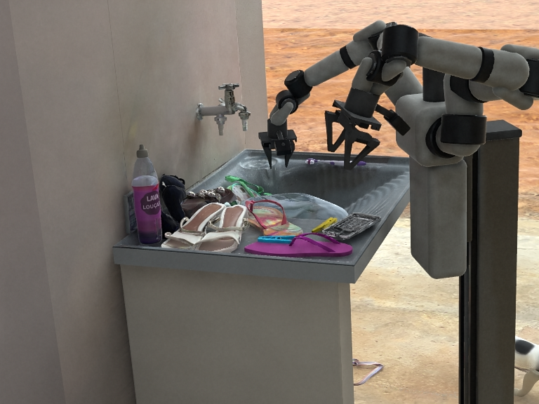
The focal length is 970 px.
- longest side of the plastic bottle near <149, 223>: 0.7 ft.
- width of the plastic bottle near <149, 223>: 0.2 ft.
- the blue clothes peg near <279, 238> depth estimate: 7.4 ft.
